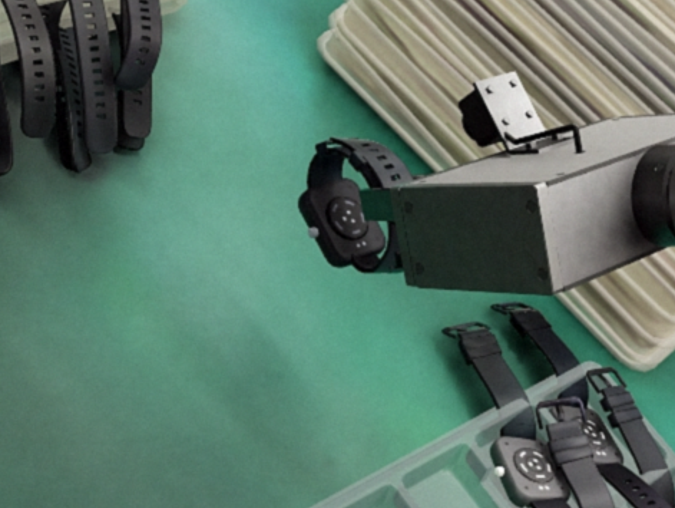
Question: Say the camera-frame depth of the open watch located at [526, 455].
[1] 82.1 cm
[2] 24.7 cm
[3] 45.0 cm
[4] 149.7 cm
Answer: 1

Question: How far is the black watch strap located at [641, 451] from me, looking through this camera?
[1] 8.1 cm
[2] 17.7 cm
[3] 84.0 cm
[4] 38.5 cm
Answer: 3

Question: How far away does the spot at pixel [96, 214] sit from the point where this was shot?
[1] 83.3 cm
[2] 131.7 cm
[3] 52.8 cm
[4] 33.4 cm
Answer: 1

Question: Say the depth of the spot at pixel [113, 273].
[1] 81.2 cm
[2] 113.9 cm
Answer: 1

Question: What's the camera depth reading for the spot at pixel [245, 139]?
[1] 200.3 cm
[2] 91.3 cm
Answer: 2

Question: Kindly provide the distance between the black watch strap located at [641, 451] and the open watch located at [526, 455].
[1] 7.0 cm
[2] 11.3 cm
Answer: 1

